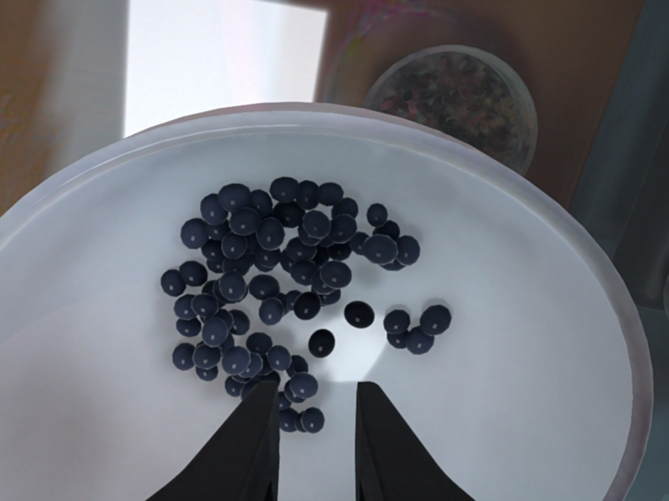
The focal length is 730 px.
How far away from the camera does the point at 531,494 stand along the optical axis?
150 millimetres

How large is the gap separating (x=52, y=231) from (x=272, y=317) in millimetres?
52

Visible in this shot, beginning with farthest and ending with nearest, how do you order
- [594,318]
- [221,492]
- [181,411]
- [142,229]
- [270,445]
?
[181,411] > [142,229] > [594,318] > [270,445] > [221,492]

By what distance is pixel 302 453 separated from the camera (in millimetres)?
178

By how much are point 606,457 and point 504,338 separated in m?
0.03

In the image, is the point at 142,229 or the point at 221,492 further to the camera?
the point at 142,229

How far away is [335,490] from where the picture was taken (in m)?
0.17

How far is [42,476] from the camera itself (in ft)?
0.48

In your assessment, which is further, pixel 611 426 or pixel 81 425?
pixel 81 425

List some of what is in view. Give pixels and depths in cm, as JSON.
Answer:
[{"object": "black beans", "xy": [264, 232], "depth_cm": 14.7}, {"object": "black bean", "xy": [310, 308], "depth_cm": 15.6}]

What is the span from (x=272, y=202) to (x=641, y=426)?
80 millimetres

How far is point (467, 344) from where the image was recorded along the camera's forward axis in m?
0.17

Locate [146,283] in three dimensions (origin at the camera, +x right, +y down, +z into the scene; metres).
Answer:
(-0.041, 0.007, 0.160)

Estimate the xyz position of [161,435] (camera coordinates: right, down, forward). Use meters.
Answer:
(-0.040, 0.043, 0.170)

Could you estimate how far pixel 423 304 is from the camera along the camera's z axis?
0.548ft

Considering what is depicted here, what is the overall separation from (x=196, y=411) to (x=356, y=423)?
7.3 centimetres

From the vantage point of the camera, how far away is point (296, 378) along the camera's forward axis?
0.17 metres

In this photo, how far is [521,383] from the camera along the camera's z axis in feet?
0.51
